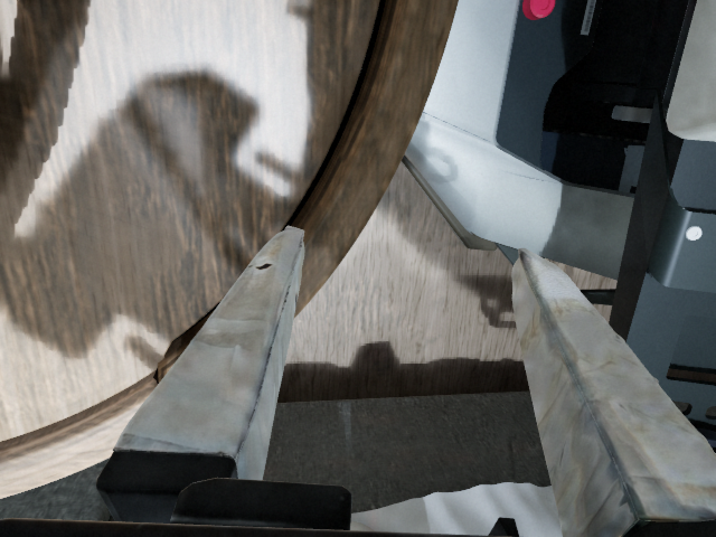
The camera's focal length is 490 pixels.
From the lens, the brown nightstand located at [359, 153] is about 5.5 inches away.
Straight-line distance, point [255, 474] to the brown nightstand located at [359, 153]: 3.6 inches.
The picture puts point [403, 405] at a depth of 28.2 inches.
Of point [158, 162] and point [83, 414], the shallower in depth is point [158, 162].
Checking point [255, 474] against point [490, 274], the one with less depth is point [255, 474].
